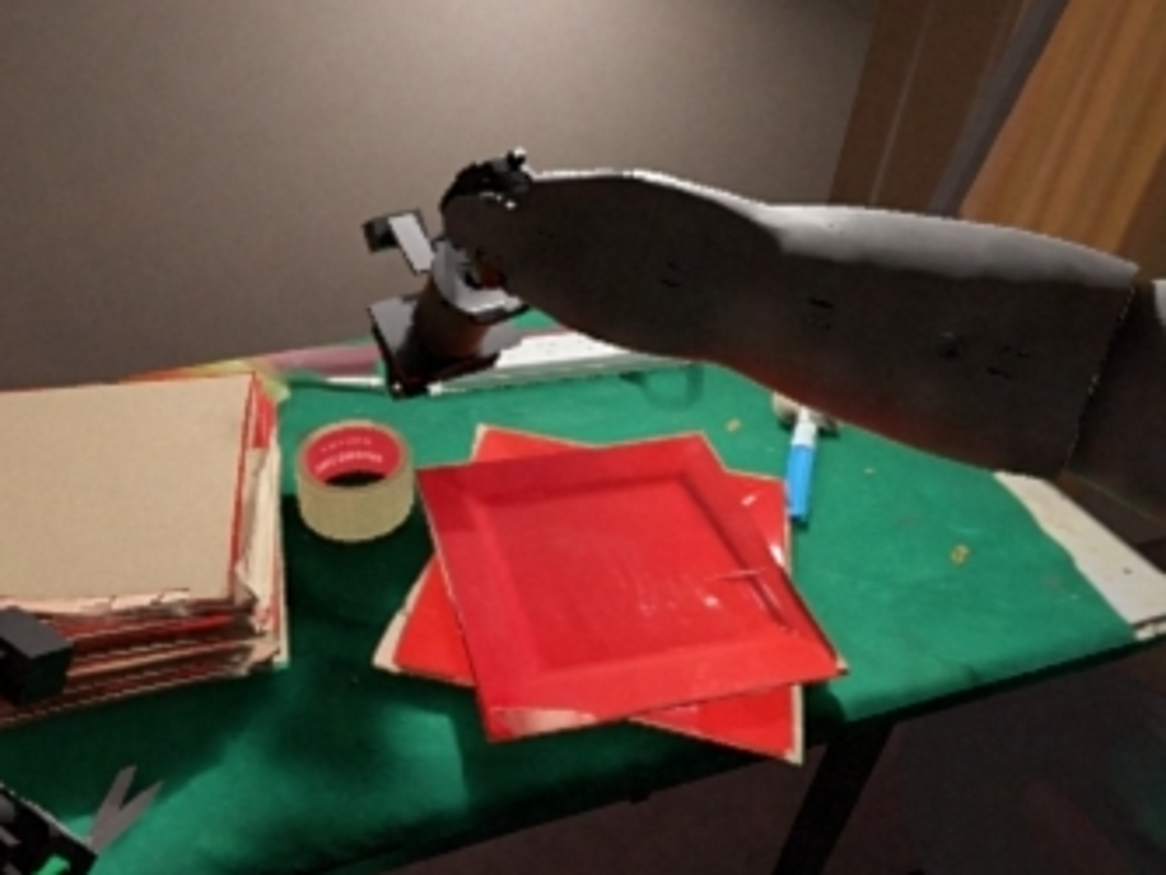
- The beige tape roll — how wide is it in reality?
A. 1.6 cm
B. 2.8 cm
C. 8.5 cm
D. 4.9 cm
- C. 8.5 cm
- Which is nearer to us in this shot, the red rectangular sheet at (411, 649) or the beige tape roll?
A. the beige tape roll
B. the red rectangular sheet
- B. the red rectangular sheet
